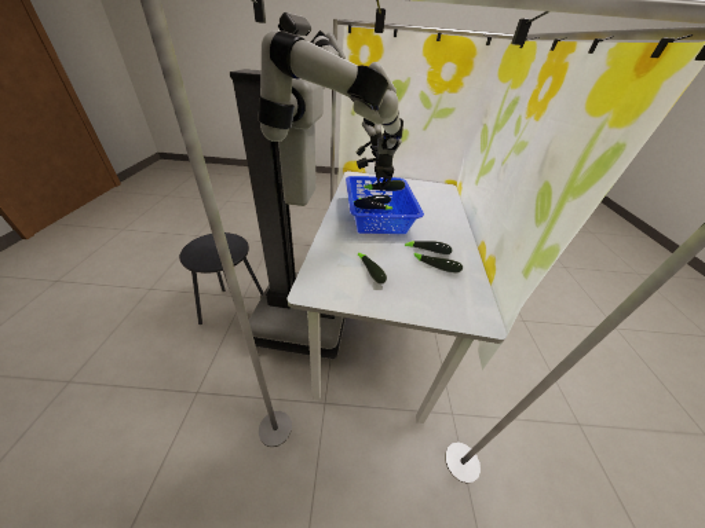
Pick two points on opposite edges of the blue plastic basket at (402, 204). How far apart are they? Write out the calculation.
Real size ~ 28.4 cm
Edges: (348, 204), (419, 204)
Size in the image = 419 - 348 = 71 px
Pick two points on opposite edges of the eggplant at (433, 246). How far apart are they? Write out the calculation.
Real size ~ 15.8 cm
Edges: (409, 242), (452, 250)
Size in the image = sqrt((452 - 409)**2 + (250 - 242)**2) = 44 px
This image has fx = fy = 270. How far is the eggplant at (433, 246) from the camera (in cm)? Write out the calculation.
Distance from the camera = focal length * real size / size in the image = 270 * 15.8 / 44 = 97.0 cm
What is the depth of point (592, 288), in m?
2.06
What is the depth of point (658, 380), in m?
1.50
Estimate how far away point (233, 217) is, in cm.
246.9
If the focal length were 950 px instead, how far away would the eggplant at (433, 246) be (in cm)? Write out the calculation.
Distance from the camera = focal length * real size / size in the image = 950 * 15.8 / 44 = 341.1 cm
